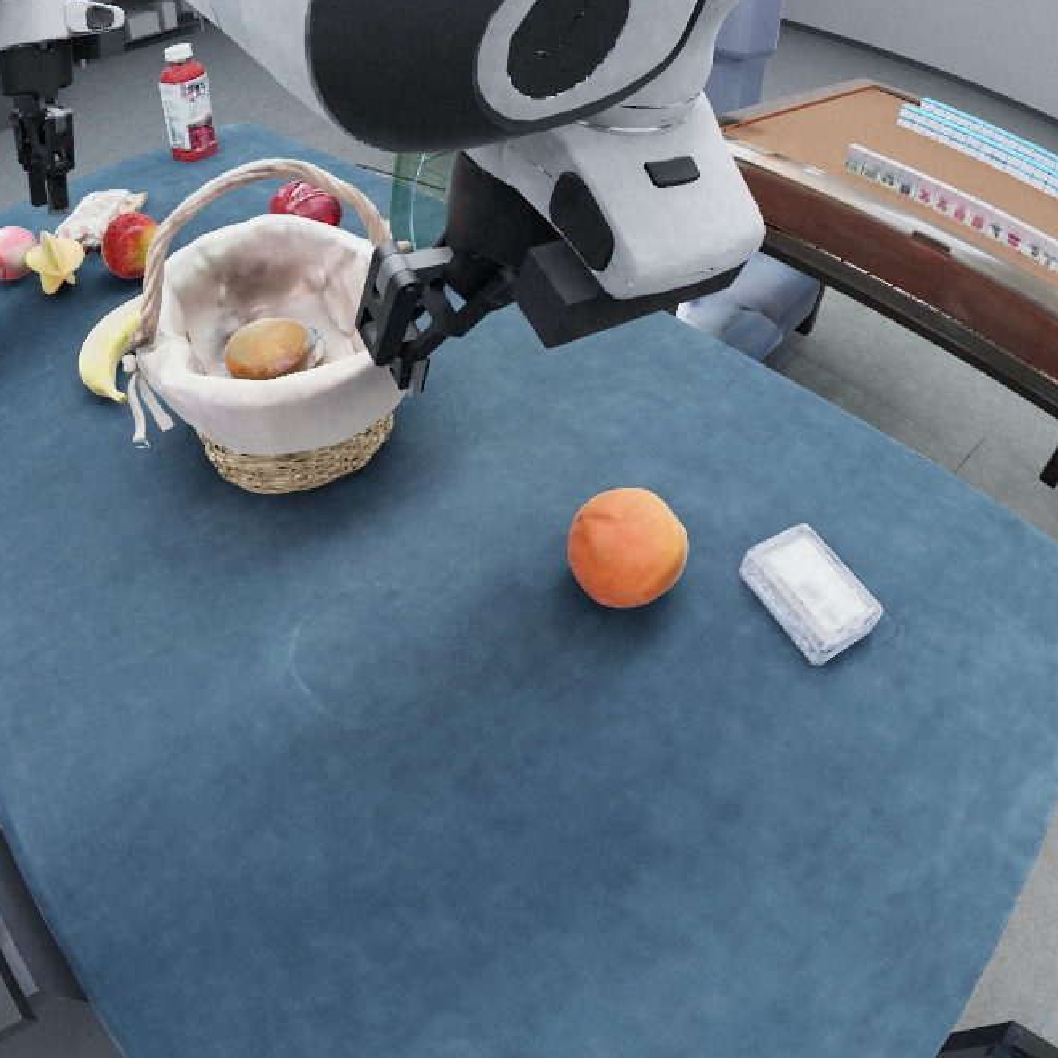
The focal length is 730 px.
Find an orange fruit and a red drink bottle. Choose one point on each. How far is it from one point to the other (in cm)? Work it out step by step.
Orange fruit: pixel (628, 548), depth ≈ 41.1 cm
Red drink bottle: pixel (188, 105), depth ≈ 96.7 cm
Difference across the image ≈ 75.8 cm
Depth difference = 96.7 - 41.1 = 55.6 cm
Distance = √(difference across the image² + depth difference²) = √(75.8² + 55.6²) = 94.0 cm
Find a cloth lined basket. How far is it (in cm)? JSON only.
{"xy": [235, 272], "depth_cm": 57.9}
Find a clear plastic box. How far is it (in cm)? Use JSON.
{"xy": [792, 577], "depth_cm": 44.0}
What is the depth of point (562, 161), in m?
0.216
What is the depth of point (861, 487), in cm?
53.0
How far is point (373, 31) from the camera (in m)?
0.116
